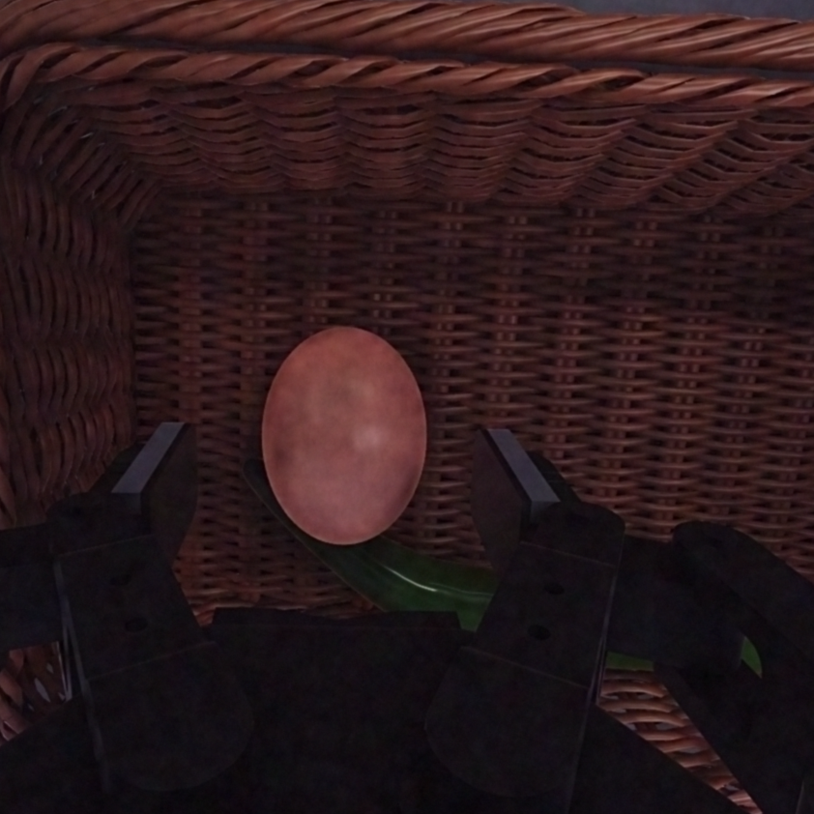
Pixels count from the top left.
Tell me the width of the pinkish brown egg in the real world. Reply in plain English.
Just about 4.1 cm.
